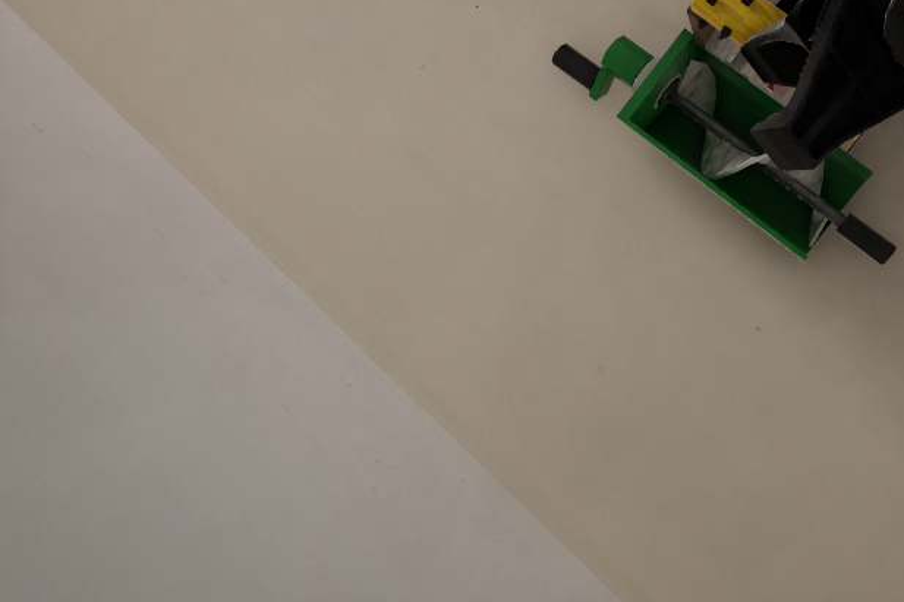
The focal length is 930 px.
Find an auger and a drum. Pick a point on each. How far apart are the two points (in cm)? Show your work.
Auger: at (698, 87), depth ≈ 55.8 cm
Drum: at (742, 12), depth ≈ 41.8 cm
Difference across the image ≈ 1.9 cm
Depth difference = 55.8 - 41.8 = 14.0 cm
Total distance = √(difference across the image² + depth difference²) = √(1.9² + 14.0²) = 14.1 cm
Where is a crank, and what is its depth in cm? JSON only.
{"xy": [598, 82], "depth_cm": 57.7}
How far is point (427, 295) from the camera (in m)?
0.65
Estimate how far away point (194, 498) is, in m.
0.38
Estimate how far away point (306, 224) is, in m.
0.67
